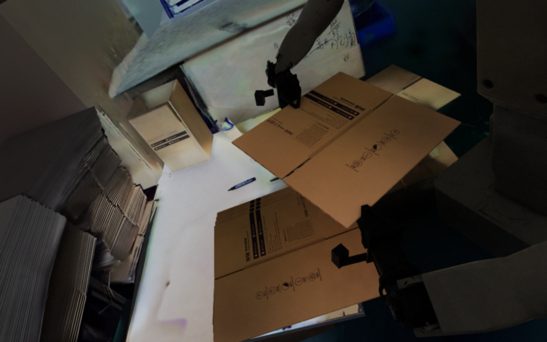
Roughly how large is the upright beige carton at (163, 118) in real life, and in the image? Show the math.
Actual span ≈ 38.9 cm
Opposite edges: (146, 91), (194, 165)
Apparent span = √((194 - 146)² + (165 - 91)²) = 88 px
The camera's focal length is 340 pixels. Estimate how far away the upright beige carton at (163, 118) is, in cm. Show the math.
Distance from the camera = focal length · actual span / apparent span = 340 · 38.9 / 88 = 150.3 cm
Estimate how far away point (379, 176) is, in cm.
78.2
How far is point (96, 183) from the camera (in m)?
1.287
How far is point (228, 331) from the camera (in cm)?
86.6
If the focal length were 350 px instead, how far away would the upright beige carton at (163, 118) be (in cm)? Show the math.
Distance from the camera = focal length · actual span / apparent span = 350 · 38.9 / 88 = 154.7 cm
